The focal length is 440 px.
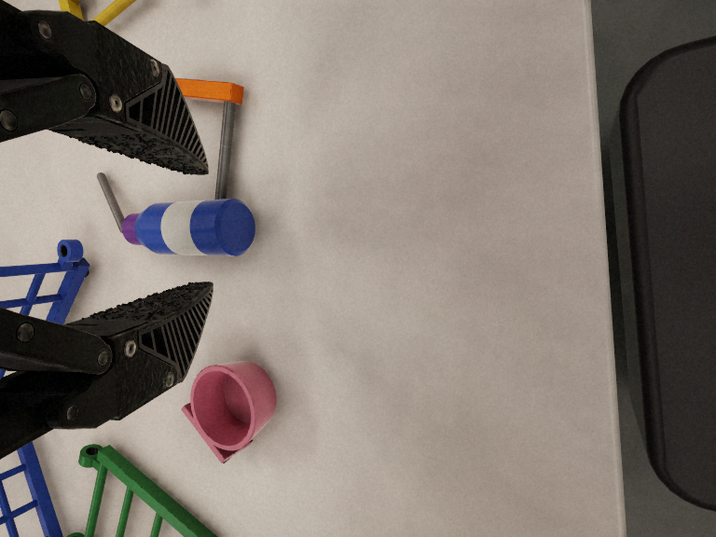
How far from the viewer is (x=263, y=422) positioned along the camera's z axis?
0.217 m

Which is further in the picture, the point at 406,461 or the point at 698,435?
the point at 698,435

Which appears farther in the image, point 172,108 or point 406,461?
point 406,461

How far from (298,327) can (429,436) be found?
0.264 ft

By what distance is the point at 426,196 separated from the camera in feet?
0.602

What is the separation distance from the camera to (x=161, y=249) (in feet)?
0.738

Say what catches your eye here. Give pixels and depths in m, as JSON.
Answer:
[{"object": "orange block", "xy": [217, 89], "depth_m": 0.217}, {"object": "bottle", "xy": [224, 226], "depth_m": 0.203}, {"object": "bowl", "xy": [242, 394], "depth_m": 0.234}, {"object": "panel", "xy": [133, 485], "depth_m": 0.274}]

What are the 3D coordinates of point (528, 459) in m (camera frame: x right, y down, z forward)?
(0.068, 0.076, 0.174)

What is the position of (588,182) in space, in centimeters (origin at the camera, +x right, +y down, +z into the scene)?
(8.3, -3.1, 15.6)

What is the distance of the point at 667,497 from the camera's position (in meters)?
0.830

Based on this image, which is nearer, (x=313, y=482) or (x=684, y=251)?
(x=313, y=482)

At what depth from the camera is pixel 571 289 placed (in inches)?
6.36

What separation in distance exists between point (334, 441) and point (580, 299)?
0.431 ft

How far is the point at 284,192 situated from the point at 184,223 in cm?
5.0

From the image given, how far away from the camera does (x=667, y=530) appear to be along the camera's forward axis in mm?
836

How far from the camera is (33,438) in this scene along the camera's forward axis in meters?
0.100

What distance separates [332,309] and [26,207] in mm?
265

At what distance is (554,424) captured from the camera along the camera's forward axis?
168 mm
